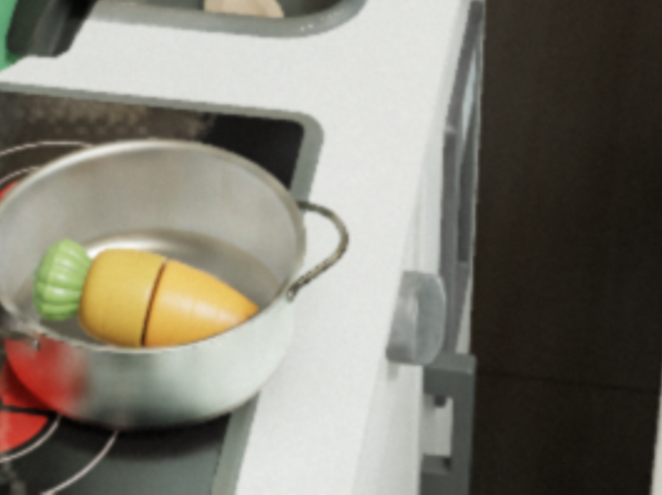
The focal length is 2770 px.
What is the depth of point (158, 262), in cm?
104.8
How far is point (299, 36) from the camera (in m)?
1.232
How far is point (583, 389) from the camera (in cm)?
185.1
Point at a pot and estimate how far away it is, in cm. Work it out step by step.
Location: (262, 247)
Edge pixels: (5, 193), (281, 365)
Span in the image = √((281 - 5)² + (365 - 193)²) = 325 px
Real span ≈ 12.6 cm
Distance = focal length · real span / span in the image = 2770 · 12.6 / 325 = 107.4 cm
